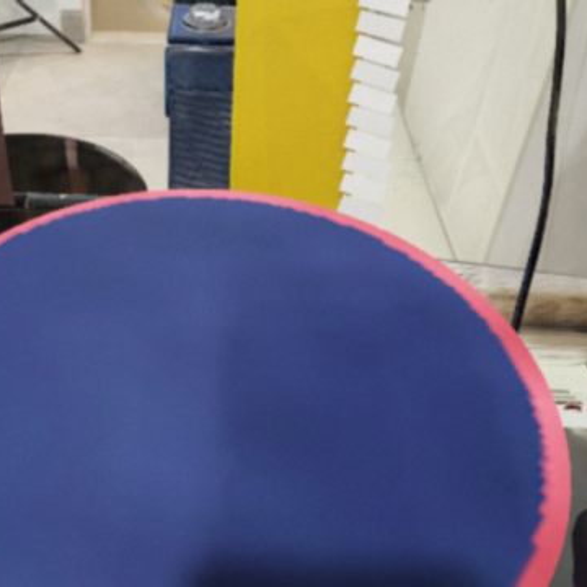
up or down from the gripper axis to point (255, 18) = up
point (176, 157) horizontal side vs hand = left
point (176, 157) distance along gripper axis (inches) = 13.0
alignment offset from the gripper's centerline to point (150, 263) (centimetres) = 1.1 left; 3.2 up
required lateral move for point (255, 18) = right
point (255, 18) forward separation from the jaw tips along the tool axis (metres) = 0.296
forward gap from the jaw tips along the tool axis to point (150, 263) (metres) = 0.034
